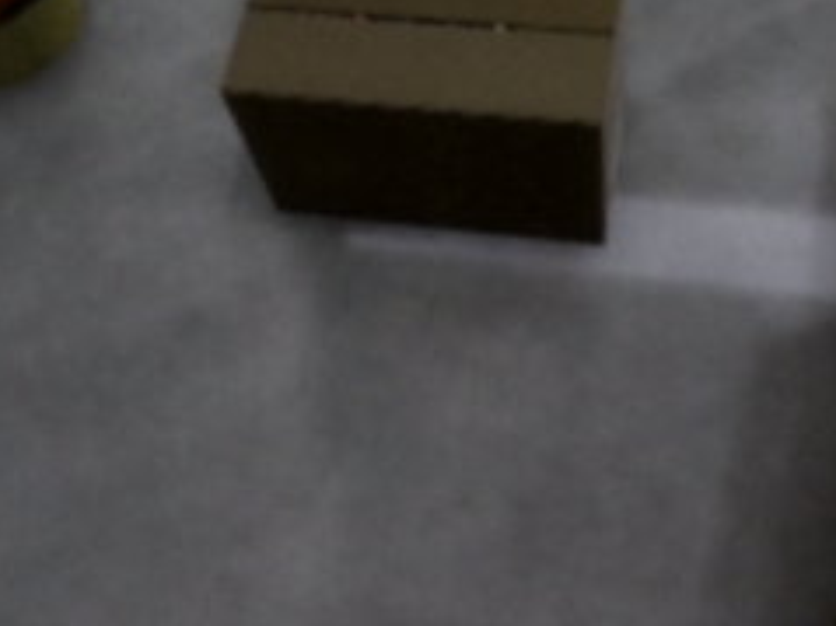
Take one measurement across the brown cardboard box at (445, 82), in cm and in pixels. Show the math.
Actual span ≈ 18.4 cm
Edges: (227, 60), (622, 101)
Apparent span = √((622 − 227)² + (101 − 60)²) = 397 px
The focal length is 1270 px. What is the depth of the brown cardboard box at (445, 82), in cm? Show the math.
Distance from the camera = focal length × actual span / apparent span = 1270 × 18.4 / 397 = 58.9 cm
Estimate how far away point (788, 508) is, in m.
0.579
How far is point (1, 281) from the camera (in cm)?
68.3
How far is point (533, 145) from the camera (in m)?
0.577
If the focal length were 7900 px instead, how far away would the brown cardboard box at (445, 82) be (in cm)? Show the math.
Distance from the camera = focal length × actual span / apparent span = 7900 × 18.4 / 397 = 366.1 cm
